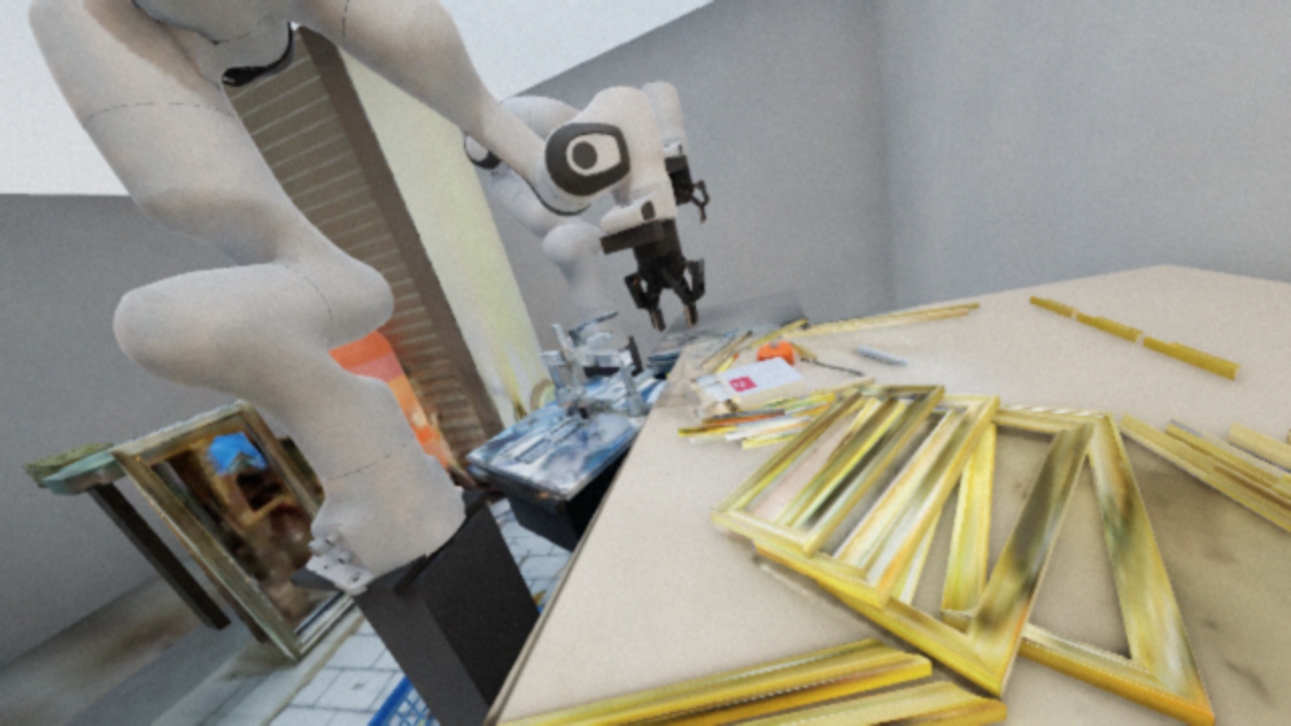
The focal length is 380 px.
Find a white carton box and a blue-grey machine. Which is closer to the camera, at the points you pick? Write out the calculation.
White carton box: pixel (769, 386), depth ≈ 63.4 cm
Blue-grey machine: pixel (533, 470), depth ≈ 70.7 cm
Compare the depths: 63.4 < 70.7
Closer: white carton box
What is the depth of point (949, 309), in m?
0.801
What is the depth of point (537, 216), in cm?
106.7
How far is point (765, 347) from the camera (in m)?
0.782
